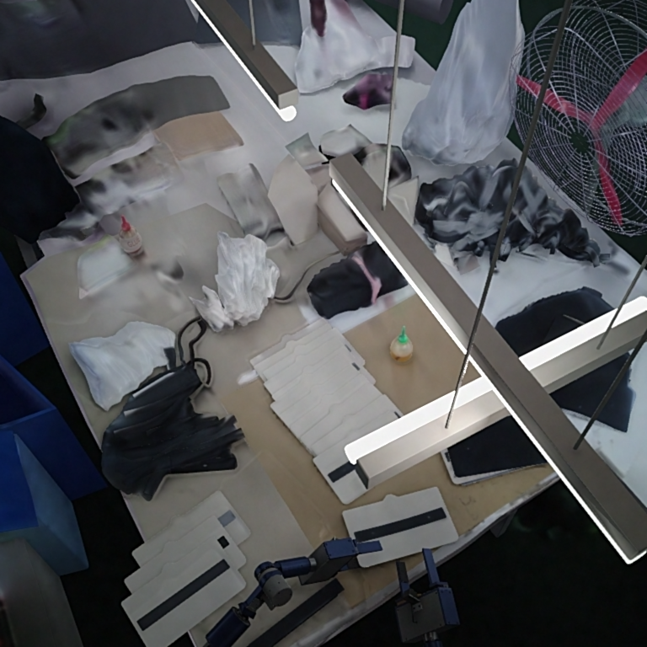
[request] Where along the depth axis is the white plastic bag at (118, 377), counting from the camera?
[reply] around 2.23 m
[request] Any idea how far the white rectangular panel at (430, 530) is from the spot at (312, 605)?
[reply] around 0.37 m
[request] Work out whether the white rectangular panel at (430, 530) or the spot at (246, 364) is the more distant one.
[reply] the spot at (246, 364)
[request] How far from the camera would you say the fan at (622, 107) is?
[reply] around 2.41 m
[request] Given the spot at (131, 456) and the spot at (620, 333), return the one farther from the camera.
[reply] the spot at (131, 456)
[request] Depth to the spot at (509, 179), please.
[reply] around 2.61 m
